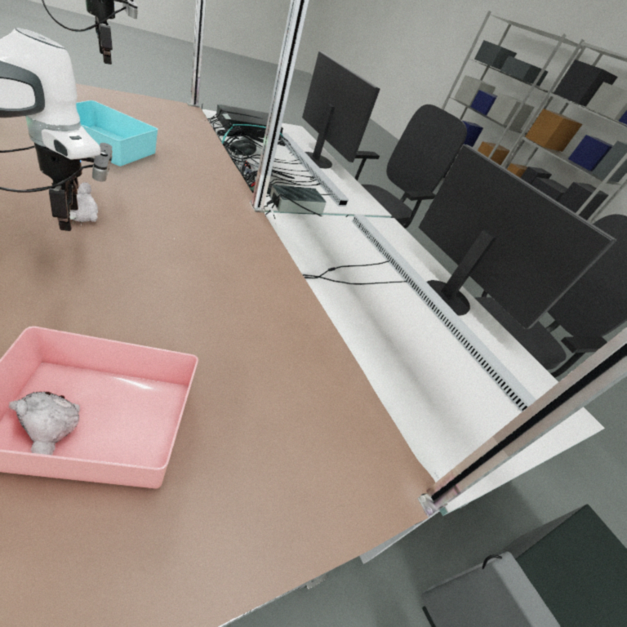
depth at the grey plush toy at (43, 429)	610 millimeters
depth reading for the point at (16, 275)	903 millimeters
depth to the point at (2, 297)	845 millimeters
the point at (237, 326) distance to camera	993 millimeters
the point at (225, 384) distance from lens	851 millimeters
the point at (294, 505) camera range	701 millimeters
